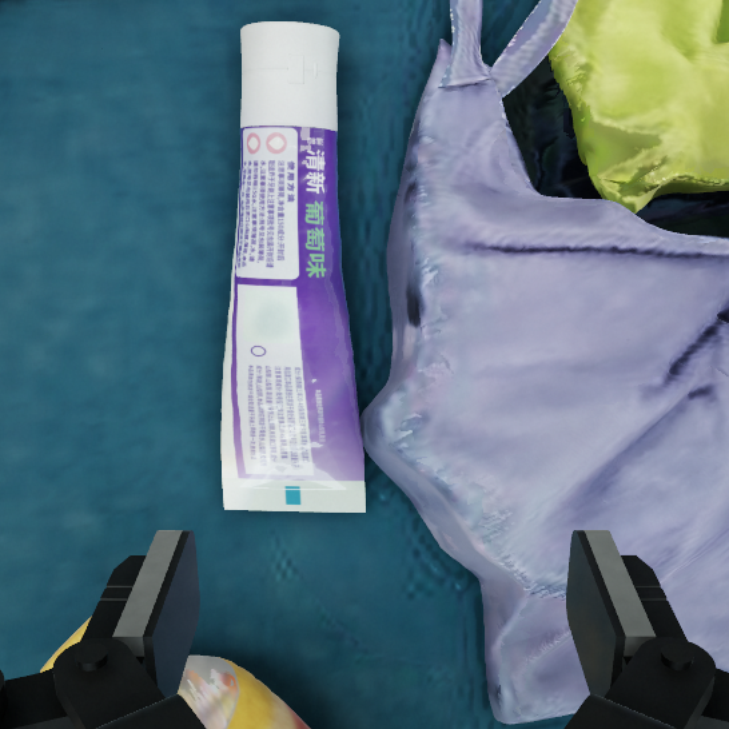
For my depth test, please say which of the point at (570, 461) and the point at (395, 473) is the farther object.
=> The farther one is the point at (395, 473).
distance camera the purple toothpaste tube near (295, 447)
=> Somewhere near 32.9cm.
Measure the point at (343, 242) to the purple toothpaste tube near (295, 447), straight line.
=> My estimate is 7.4cm.
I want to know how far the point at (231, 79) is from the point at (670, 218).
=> Around 15.7cm.
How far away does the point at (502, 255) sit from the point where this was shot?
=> The camera is 28.6cm from the point at (502, 255).
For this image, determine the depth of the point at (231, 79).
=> Estimated at 33.1cm.
